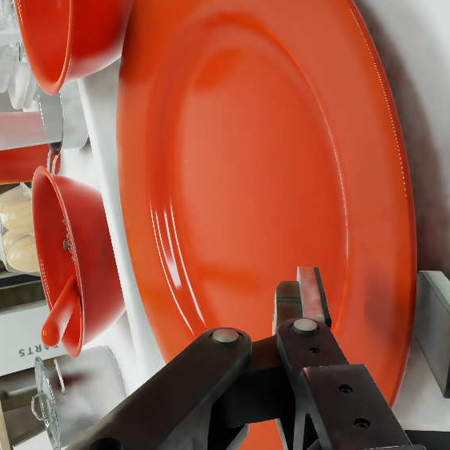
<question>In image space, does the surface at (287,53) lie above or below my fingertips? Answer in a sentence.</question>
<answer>In the camera image, the surface at (287,53) is above the fingertips.</answer>
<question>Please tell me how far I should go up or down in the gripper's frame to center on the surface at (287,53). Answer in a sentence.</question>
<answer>The up/down move of the end effector in its own frame that lines it up with the surface at (287,53) is 2.9 inches up.</answer>
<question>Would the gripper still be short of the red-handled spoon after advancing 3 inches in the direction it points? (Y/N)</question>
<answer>Y</answer>
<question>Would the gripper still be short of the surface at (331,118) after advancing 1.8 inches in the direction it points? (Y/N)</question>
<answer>N</answer>
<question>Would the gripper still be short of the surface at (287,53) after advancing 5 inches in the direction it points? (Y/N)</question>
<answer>N</answer>
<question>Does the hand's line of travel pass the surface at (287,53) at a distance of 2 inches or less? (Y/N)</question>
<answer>N</answer>
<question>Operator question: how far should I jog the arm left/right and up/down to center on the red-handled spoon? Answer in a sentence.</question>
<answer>Getting the TCP in line with the red-handled spoon takes 6.6 inches to the left and 3.7 inches down.</answer>
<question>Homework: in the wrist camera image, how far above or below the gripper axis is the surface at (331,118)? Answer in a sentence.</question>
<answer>In the wrist view, the vertical jog that puts the tool tip in line with the surface at (331,118) is 2.1 inches up.</answer>
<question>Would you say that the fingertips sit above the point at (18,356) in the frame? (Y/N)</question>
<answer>Y.</answer>
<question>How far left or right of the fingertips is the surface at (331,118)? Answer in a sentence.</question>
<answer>In the left-right direction, the surface at (331,118) is displaced from the claw by 0.4 inches to the left.</answer>
